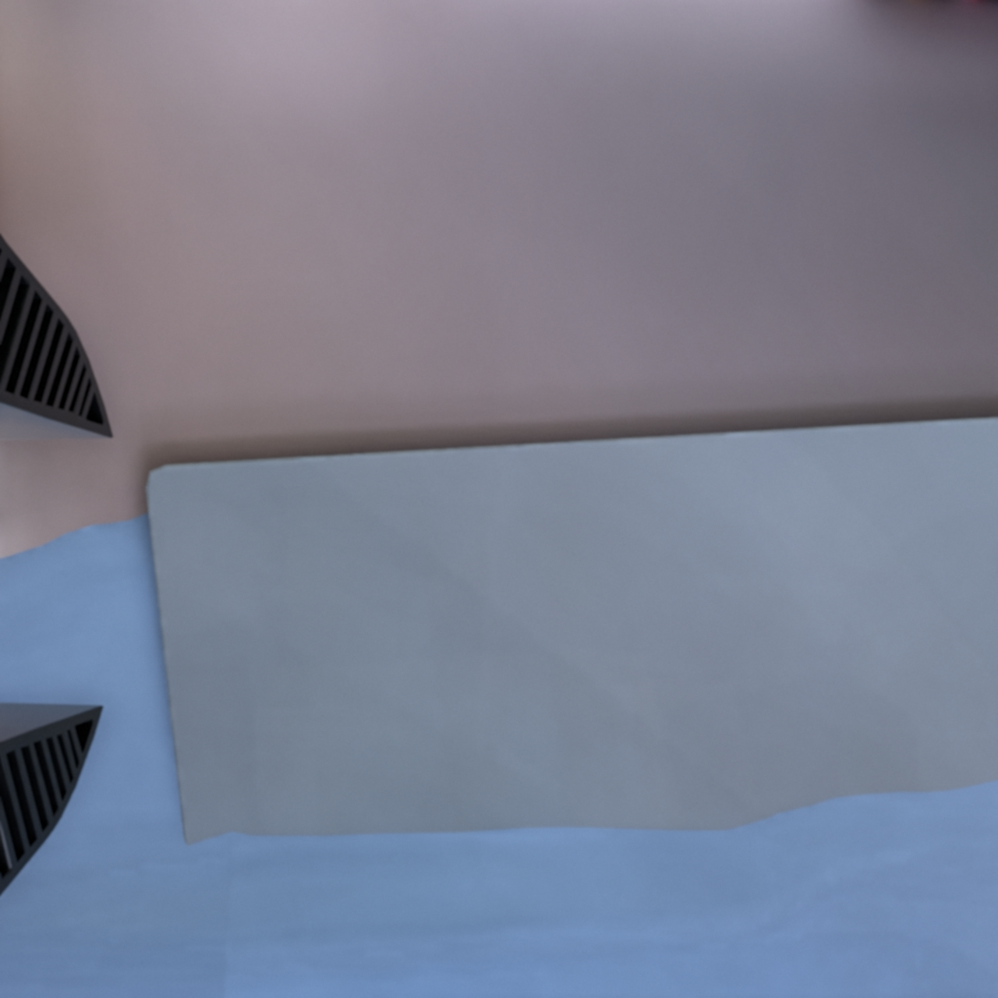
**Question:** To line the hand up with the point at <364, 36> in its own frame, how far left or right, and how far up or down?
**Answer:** 39 millimeters to the right / 101 millimeters up

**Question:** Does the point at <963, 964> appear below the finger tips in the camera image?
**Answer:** yes

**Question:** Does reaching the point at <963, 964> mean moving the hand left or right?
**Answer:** right

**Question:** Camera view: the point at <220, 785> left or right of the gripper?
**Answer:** right

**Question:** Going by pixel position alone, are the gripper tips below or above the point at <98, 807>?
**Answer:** above

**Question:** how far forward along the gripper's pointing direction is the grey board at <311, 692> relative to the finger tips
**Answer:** 43 millimeters

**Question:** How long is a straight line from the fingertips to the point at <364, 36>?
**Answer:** 118 millimeters

